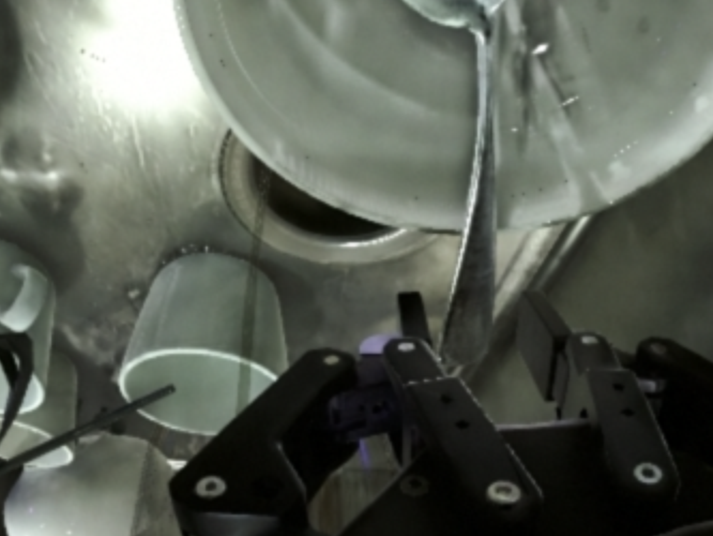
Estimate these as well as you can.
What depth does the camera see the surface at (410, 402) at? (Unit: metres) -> 0.098 metres
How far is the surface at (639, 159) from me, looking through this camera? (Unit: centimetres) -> 15.1 centimetres
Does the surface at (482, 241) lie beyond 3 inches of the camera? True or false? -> True
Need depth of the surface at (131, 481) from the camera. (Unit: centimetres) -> 33.0 centimetres
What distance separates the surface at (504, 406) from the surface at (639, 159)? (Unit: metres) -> 0.214 metres
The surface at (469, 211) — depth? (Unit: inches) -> 6.3 inches
